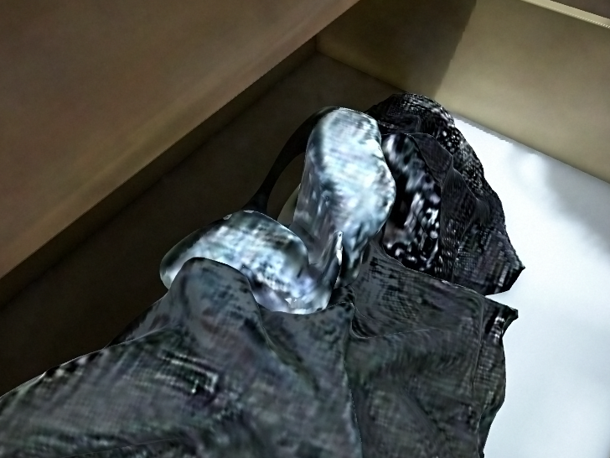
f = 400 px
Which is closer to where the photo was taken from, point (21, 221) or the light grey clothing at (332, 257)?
Point (21, 221)
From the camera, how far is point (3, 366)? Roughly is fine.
33 cm
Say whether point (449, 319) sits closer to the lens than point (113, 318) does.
Yes
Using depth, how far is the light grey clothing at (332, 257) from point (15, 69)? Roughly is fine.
14 cm
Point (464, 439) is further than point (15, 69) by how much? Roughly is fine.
12 cm
